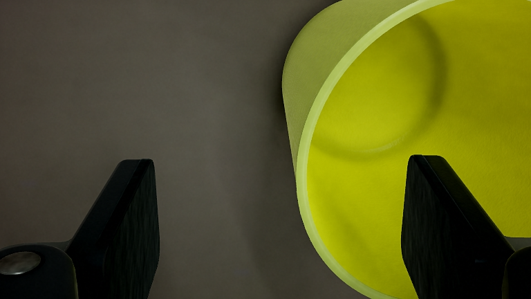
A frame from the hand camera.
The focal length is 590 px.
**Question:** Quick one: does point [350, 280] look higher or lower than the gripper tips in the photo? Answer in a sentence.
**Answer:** Point [350, 280] is lower in the photo.

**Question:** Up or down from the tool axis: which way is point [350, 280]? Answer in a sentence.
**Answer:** Move down.

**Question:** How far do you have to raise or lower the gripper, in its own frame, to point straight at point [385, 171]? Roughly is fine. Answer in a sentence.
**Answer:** It's 3 cm down.

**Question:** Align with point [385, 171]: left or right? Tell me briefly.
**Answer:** Going by the photo, right.

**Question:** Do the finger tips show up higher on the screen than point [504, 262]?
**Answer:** Yes.

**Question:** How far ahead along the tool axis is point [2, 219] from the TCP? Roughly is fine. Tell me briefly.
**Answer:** Around 8 cm forward.

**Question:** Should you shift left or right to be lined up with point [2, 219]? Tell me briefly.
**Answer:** Left for point [2, 219].

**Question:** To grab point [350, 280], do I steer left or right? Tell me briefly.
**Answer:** Confirmed: right.

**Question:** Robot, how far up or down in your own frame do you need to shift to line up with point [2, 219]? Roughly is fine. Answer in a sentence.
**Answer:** Nudge it 4 cm down.

